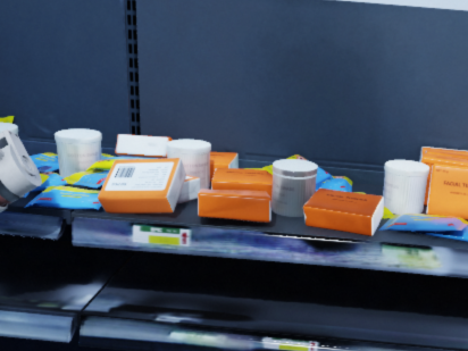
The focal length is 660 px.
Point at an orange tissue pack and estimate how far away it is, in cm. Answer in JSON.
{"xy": [222, 208], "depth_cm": 100.2}
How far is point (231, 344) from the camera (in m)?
1.08
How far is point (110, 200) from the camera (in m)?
1.01
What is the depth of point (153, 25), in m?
1.22
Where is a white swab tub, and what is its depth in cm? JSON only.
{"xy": [93, 138], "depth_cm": 115.7}
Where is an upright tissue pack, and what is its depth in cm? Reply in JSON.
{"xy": [453, 185], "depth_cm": 111.6}
